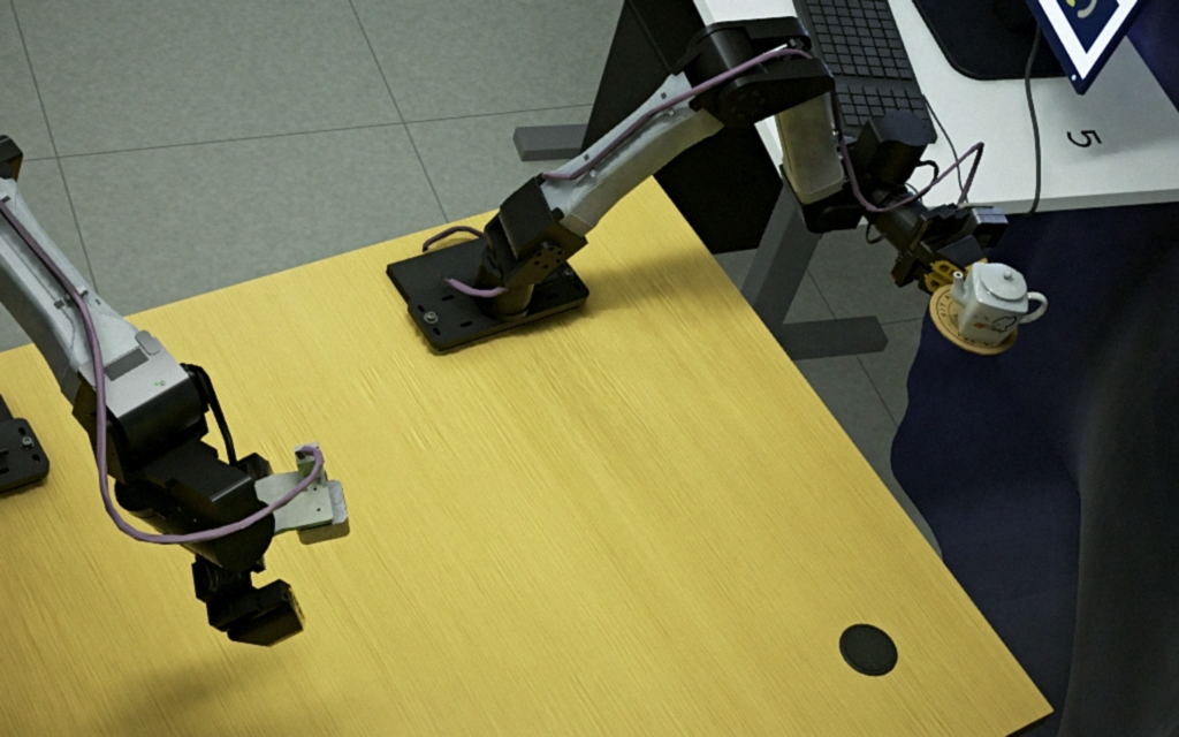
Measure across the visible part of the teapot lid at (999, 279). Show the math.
Real size ~ 5.1 cm
Edge pixels: (981, 270), (1025, 292)
Apparent size = sqrt((1025 - 981)**2 + (292 - 270)**2) = 49 px
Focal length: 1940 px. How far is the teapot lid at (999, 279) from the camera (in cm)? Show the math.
Depth = focal length * real size / apparent size = 1940 * 5.1 / 49 = 201.9 cm
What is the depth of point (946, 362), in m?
3.300
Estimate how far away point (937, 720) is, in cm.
190.2
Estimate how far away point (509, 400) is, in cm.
204.7
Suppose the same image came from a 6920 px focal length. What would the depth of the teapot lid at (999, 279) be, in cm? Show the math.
Depth = focal length * real size / apparent size = 6920 * 5.1 / 49 = 720.2 cm
